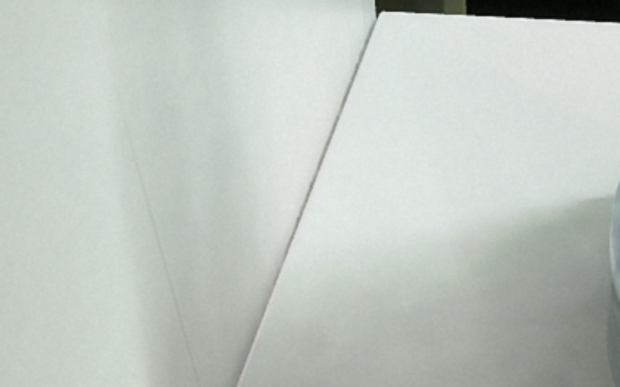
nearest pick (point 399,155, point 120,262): point 120,262
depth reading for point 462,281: 0.28 metres
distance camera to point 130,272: 0.22 metres
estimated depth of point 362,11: 0.33 metres
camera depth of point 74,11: 0.20 metres
